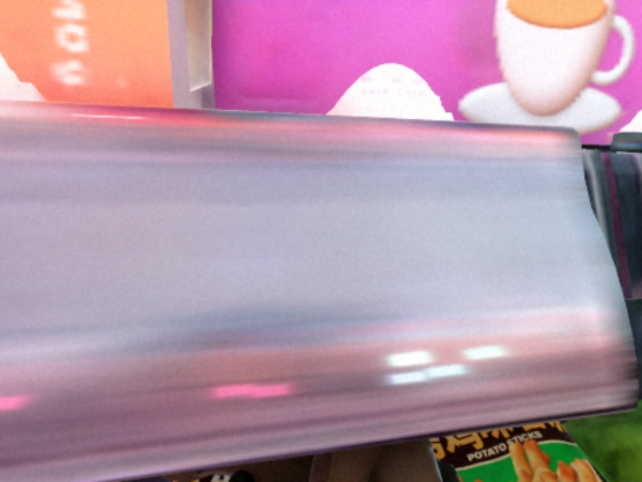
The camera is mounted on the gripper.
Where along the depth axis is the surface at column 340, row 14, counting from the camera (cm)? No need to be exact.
10 cm
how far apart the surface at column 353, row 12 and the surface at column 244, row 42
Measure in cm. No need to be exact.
3 cm
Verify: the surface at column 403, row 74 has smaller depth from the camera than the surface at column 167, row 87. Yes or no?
no
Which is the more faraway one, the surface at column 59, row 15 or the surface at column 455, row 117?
the surface at column 455, row 117
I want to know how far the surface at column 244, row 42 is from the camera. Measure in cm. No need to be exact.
10 cm
